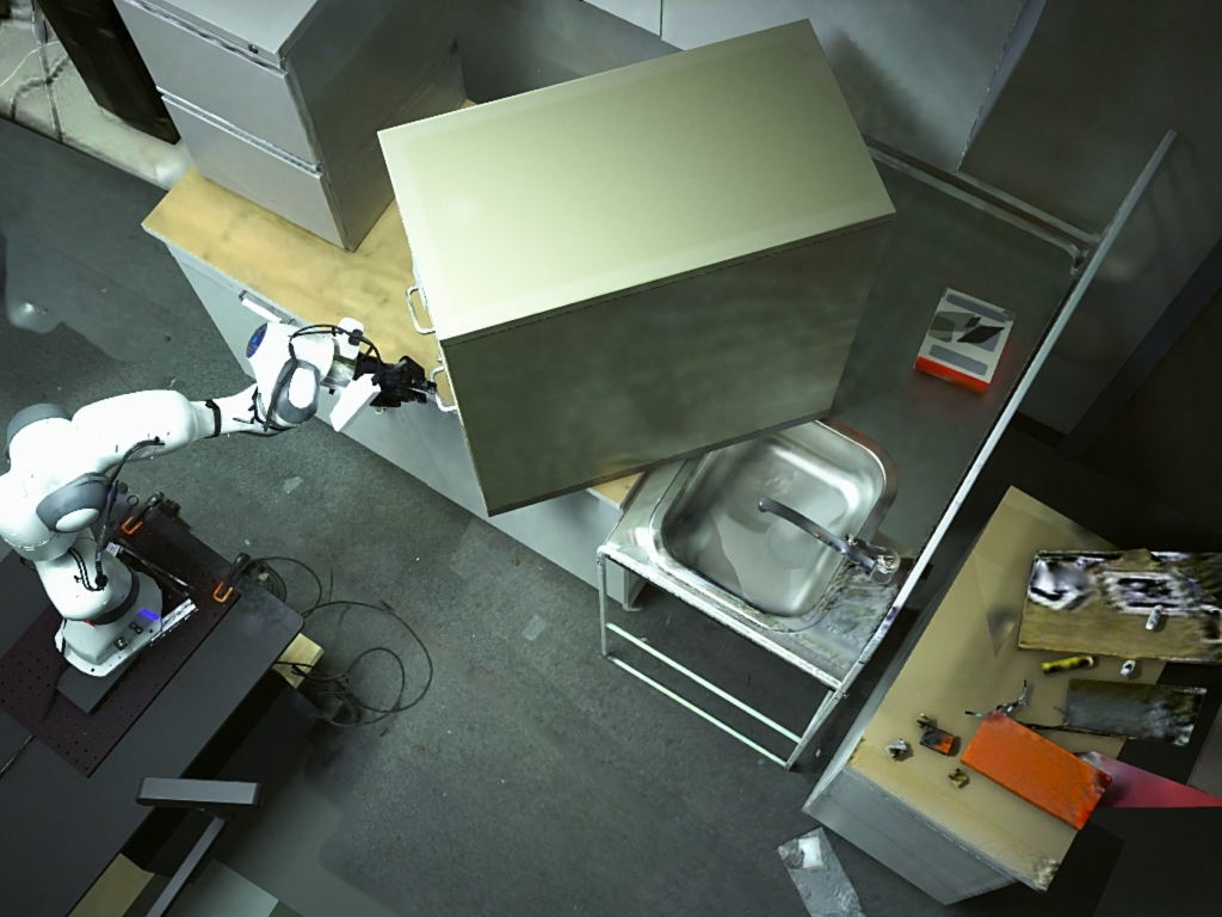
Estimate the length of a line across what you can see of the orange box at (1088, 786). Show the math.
Actual size ≈ 15.0 cm
Edges: (1072, 828), (1102, 754)
Size in the image = √((1102 - 1072)² + (828 - 754)²) = 80 px
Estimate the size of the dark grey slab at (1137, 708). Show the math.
Actual size ≈ 23.7 cm
Edges: (1067, 696), (1196, 718)
Size in the image = √((1196 - 1067)² + (718 - 696)²) = 131 px
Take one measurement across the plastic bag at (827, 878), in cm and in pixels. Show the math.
Actual size ≈ 12.2 cm
Edges: (799, 892), (844, 870)
Size in the image = √((844 - 799)² + (892 - 870)²) = 50 px
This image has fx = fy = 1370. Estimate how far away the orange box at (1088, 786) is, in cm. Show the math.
Depth = focal length × actual size / size in the image = 1370 × 15.0 / 80 = 256.9 cm
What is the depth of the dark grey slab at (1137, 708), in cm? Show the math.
Depth = focal length × actual size / size in the image = 1370 × 23.7 / 131 = 247.9 cm
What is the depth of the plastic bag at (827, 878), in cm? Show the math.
Depth = focal length × actual size / size in the image = 1370 × 12.2 / 50 = 334.3 cm
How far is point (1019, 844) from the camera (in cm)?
247.0
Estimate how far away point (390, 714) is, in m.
3.46
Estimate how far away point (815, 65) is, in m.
2.17
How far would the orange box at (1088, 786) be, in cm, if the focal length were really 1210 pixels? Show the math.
Depth = focal length × actual size / size in the image = 1210 × 15.0 / 80 = 226.9 cm
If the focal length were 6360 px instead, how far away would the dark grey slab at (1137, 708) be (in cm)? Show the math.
Depth = focal length × actual size / size in the image = 6360 × 23.7 / 131 = 1150.6 cm
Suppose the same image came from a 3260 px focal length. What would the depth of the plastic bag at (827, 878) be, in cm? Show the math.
Depth = focal length × actual size / size in the image = 3260 × 12.2 / 50 = 795.4 cm
